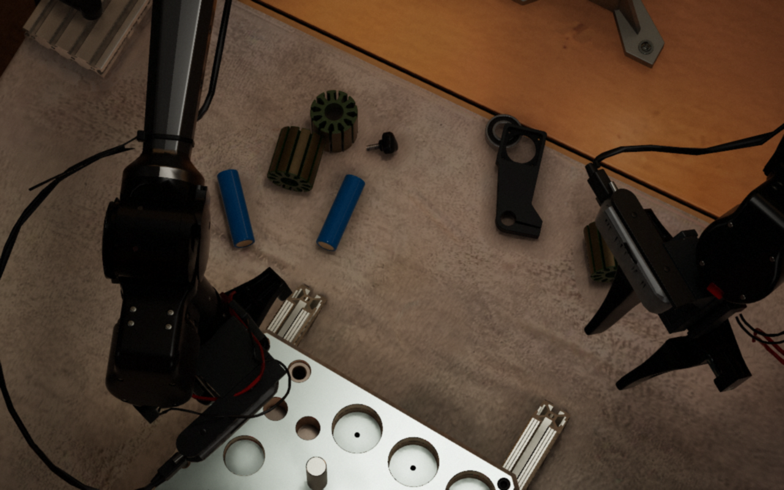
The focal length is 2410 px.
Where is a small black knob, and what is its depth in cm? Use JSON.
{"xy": [392, 147], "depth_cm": 203.8}
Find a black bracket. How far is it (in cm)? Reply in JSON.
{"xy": [518, 180], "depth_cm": 203.0}
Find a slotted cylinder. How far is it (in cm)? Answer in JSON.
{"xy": [336, 130], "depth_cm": 201.5}
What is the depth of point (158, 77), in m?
1.663
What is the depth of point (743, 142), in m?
1.681
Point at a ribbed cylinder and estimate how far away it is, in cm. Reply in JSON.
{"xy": [297, 164], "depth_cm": 200.8}
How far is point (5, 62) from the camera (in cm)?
288.9
